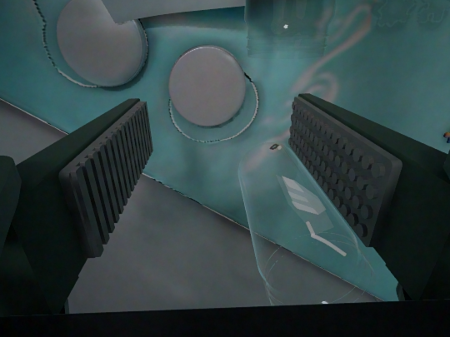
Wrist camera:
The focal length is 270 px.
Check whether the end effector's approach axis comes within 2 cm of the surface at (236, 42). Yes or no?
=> No
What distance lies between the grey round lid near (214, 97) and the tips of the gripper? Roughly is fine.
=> 7 cm
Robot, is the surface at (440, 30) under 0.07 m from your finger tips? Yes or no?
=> No
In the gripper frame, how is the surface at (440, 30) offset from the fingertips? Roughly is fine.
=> Right: 15 cm, up: 4 cm, forward: 8 cm
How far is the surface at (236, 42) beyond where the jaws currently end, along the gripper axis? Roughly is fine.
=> 8 cm
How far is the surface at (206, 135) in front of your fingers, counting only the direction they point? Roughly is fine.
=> 8 cm
